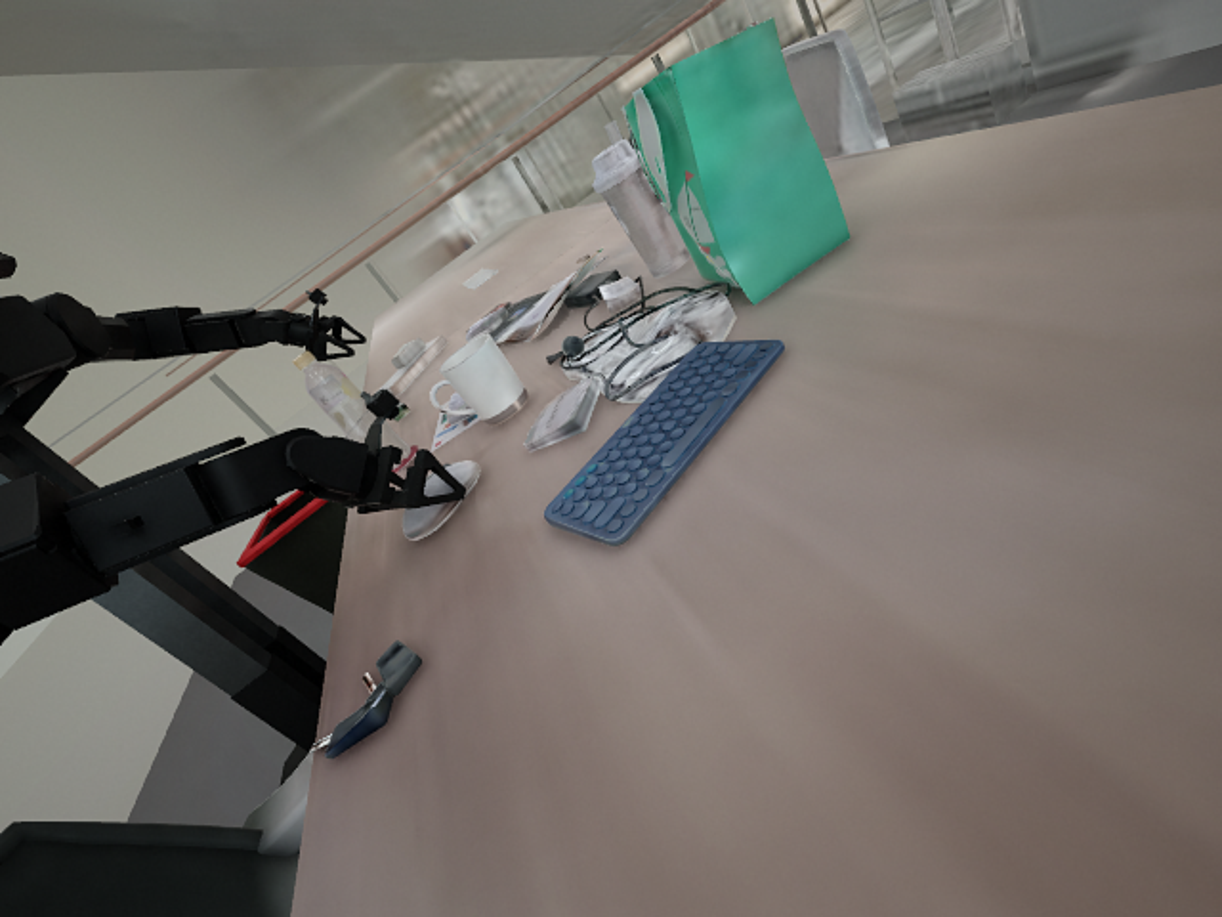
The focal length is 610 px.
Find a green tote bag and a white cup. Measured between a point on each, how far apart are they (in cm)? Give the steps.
Green tote bag: pixel (749, 155), depth ≈ 66.5 cm
White cup: pixel (474, 377), depth ≈ 85.5 cm
Offset in the image plane ≈ 40.3 cm
Depth offset = 85.5 − 66.5 = 19.0 cm
Straight-line distance = √(offset in the image plane² + depth offset²) = √(40.3² + 19.0²) = 44.6 cm
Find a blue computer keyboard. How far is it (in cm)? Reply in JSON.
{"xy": [690, 390], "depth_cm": 61.6}
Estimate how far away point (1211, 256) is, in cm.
38.9
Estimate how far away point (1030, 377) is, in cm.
39.6
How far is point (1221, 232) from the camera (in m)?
0.40
